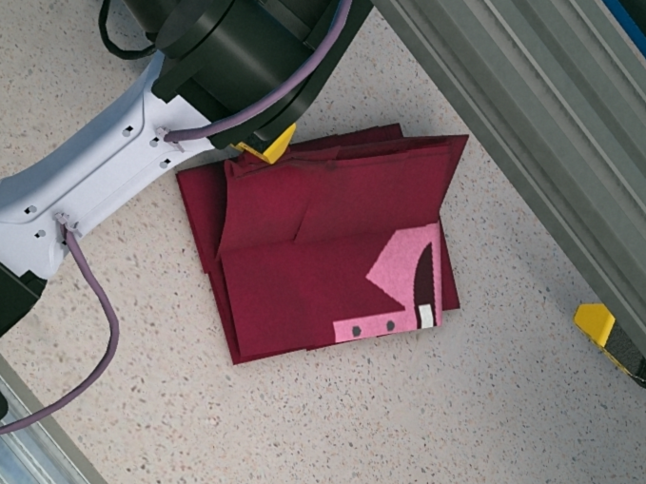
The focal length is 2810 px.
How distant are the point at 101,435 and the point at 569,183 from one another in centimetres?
108.5

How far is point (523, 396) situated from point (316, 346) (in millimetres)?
212

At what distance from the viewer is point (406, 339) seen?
2.26 meters

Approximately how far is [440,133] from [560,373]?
22.4 centimetres

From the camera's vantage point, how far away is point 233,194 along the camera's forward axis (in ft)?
6.97

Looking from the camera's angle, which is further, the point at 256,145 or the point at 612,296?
the point at 256,145

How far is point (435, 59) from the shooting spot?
1028 mm

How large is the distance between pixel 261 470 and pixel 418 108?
1.189ft

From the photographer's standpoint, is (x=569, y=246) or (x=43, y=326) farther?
(x=43, y=326)

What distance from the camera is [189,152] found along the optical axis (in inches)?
69.86

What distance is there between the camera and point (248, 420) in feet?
7.06

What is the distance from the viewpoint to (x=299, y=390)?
218.7cm

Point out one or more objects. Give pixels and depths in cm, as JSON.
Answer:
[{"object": "shirt", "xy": [286, 261], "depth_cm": 218.5}]

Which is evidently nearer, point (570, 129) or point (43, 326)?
point (570, 129)

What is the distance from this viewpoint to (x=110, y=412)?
2080 millimetres

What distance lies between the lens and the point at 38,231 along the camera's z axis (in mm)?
1831

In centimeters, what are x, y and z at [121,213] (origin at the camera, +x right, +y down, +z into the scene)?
(-15.3, -2.2, 213.1)

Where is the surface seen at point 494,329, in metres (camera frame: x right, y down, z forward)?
(0.141, 0.072, 2.320)
